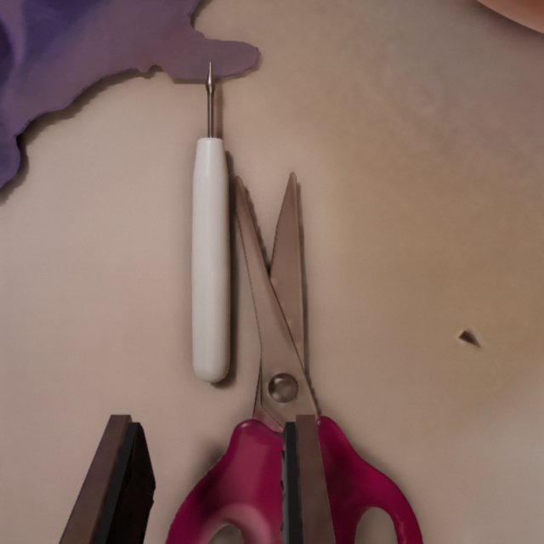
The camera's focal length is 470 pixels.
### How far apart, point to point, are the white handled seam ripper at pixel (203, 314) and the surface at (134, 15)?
8.1 cm.

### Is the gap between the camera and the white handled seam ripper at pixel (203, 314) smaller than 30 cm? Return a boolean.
True

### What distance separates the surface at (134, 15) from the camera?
12.3 cm.

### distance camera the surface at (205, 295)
12.9 cm.

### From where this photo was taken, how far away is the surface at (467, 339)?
14.1 cm.

